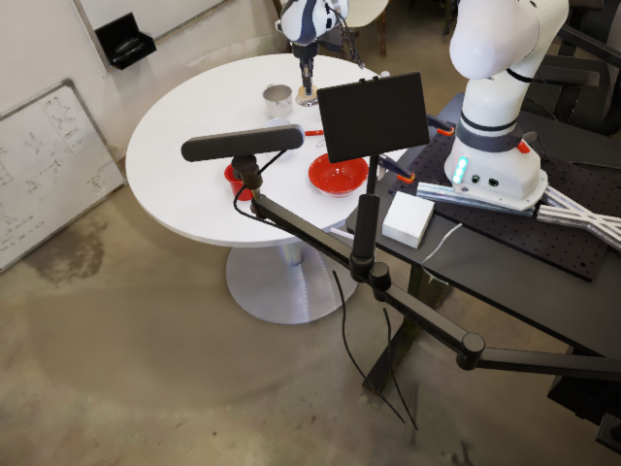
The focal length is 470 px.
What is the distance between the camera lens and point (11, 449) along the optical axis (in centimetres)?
166.2

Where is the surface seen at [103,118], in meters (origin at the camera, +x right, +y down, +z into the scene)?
(-1.013, -0.558, 2.291)

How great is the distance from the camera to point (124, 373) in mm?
1806

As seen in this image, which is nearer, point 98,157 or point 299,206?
point 299,206

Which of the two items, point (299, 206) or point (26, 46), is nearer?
point (299, 206)

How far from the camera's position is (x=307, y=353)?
1.79m

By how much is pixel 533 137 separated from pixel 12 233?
2172mm

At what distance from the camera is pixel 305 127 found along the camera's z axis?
4.882ft

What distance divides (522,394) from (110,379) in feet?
4.96

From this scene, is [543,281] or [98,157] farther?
[98,157]

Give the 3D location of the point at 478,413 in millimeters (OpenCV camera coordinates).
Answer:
(573, 613, 1595)

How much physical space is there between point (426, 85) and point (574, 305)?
2177mm

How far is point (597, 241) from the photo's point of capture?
3.172 ft

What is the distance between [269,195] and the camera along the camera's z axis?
4.297 ft

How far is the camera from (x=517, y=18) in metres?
0.76

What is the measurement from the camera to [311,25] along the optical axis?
1087 millimetres

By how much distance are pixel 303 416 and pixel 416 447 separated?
1.291 feet
